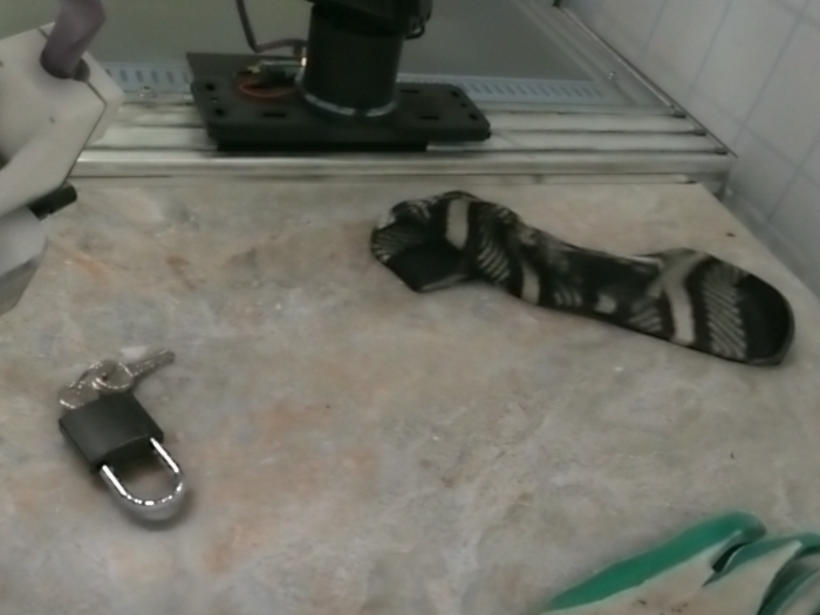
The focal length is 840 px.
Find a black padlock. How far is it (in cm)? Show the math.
Pixel: (124, 441)
Edge pixels: (100, 473), (161, 429)
Size in the image = √((161 − 100)² + (473 − 429)²) = 75 px
Physical size ≈ 3.0 cm
Distance = focal length × physical size / size in the image = 840 × 3.0 / 75 = 33.6 cm
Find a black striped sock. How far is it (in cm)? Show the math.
Pixel: (428, 238)
Edge pixels: (373, 227), (795, 320)
Size in the image = √((795 − 373)² + (320 − 227)²) = 432 px
Physical size ≈ 24.4 cm
Distance = focal length × physical size / size in the image = 840 × 24.4 / 432 = 47.4 cm
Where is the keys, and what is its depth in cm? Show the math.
Pixel: (116, 373)
Edge pixels: (57, 395), (174, 355)
Size in the image = √((174 − 57)² + (395 − 355)²) = 124 px
Physical size ≈ 5.7 cm
Distance = focal length × physical size / size in the image = 840 × 5.7 / 124 = 38.6 cm
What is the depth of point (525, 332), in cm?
45.2
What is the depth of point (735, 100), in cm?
66.3
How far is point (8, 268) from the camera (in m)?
0.169
